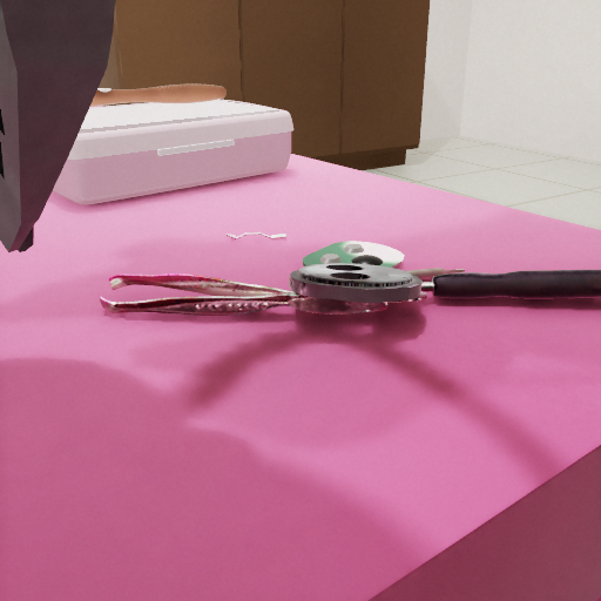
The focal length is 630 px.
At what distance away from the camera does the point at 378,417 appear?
0.117 metres

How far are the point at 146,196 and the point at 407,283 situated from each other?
0.156 m

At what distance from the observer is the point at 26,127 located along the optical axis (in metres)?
0.098

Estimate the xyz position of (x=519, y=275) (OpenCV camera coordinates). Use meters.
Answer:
(0.057, -0.007, 0.162)

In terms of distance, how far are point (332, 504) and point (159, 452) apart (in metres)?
0.032

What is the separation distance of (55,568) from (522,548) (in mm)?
72

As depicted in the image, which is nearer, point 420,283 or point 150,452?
point 150,452

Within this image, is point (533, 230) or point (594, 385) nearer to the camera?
point (594, 385)

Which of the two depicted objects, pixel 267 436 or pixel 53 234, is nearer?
pixel 267 436

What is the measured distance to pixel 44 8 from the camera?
0.091 meters

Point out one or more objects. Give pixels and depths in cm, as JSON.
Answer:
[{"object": "tweezers", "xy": [256, 298], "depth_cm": 15.4}, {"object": "plastic box", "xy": [228, 134], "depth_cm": 28.0}, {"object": "small black screwdriver", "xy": [493, 287], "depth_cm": 16.2}]

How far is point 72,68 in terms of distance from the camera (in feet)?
0.324

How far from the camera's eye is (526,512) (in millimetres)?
99

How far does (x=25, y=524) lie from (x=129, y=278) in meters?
0.081

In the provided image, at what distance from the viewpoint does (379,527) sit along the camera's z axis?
0.091 metres

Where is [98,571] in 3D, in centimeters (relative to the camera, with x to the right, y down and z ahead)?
(-2.7, 3.6, 8.4)

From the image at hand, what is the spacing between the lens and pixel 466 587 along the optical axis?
95 millimetres

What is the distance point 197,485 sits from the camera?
0.327ft
